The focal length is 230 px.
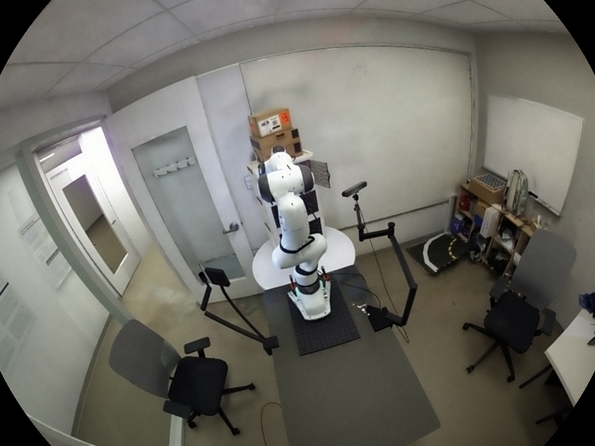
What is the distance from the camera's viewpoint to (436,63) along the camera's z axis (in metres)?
1.585

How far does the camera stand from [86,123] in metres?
1.128

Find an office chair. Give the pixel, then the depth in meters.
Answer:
(201, 384), 1.299 meters

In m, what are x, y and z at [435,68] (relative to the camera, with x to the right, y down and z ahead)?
(1.370, -1.532, 1.619)

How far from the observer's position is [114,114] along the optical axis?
1.356 metres

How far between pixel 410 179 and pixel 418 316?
1.437 m

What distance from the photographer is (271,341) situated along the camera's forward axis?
104.1cm

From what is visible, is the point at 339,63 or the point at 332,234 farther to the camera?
the point at 332,234

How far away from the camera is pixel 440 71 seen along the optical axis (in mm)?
1634

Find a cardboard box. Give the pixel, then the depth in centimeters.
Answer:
(267,121), 149.8 centimeters

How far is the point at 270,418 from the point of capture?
1.398 m

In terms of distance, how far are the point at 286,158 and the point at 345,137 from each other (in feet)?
4.210

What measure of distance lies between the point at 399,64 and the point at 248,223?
7.026 feet

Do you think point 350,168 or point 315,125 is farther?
point 350,168

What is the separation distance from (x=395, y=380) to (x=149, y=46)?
7.746 ft

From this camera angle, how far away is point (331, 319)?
1097 mm

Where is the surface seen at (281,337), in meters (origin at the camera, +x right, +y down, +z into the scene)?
(-0.082, 0.589, 1.074)

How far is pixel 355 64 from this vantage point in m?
1.591
